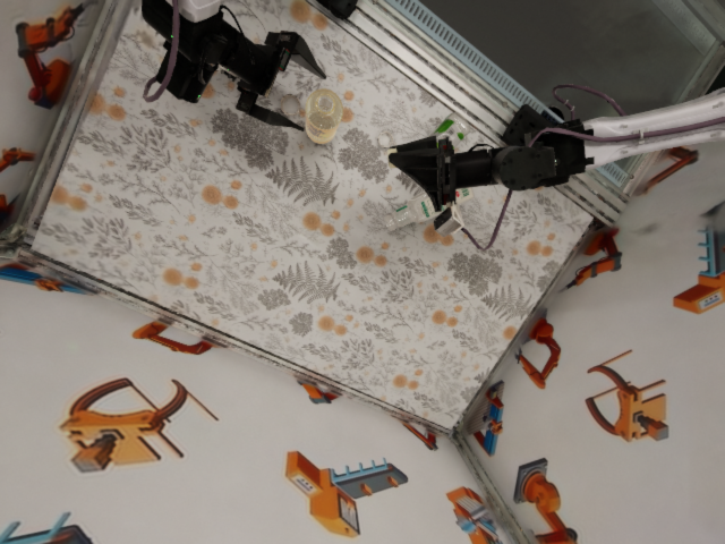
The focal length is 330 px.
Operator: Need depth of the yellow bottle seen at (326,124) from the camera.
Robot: Estimated at 538 millimetres.
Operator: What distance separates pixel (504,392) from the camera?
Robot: Its depth is about 933 millimetres.
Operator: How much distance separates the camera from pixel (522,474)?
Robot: Close to 777 millimetres.
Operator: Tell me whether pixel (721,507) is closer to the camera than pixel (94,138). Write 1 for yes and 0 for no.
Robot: 1
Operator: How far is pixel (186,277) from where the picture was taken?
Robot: The depth is 729 millimetres.
